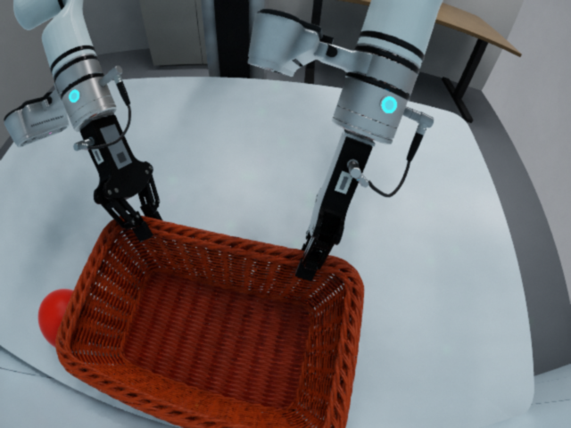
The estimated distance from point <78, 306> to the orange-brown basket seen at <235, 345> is 19.0 cm.
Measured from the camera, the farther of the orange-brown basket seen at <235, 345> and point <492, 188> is point <492, 188>.
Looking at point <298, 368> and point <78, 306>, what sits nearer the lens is point <78, 306>.
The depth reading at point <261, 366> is 30.1 cm.
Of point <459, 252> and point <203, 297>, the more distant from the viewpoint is point <459, 252>.
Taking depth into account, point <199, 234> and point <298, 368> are 19.3 cm apart.
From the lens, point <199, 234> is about 30.4 cm away.
